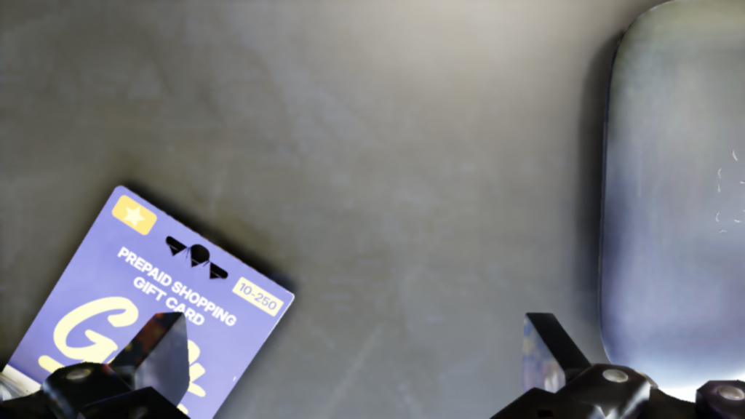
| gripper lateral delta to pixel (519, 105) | Right by 7.0 centimeters. |
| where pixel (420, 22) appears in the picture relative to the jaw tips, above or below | Above. |
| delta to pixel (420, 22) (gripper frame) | Right by 2.6 centimeters; up by 9.3 centimeters; forward by 11.7 centimeters. |
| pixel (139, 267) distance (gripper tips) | 14.4 centimeters. |
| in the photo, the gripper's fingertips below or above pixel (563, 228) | Below. |
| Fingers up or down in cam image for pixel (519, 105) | Up. |
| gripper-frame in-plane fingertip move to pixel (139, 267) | Left by 9.9 centimeters; down by 1.3 centimeters. |
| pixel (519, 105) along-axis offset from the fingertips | 11.8 centimeters. |
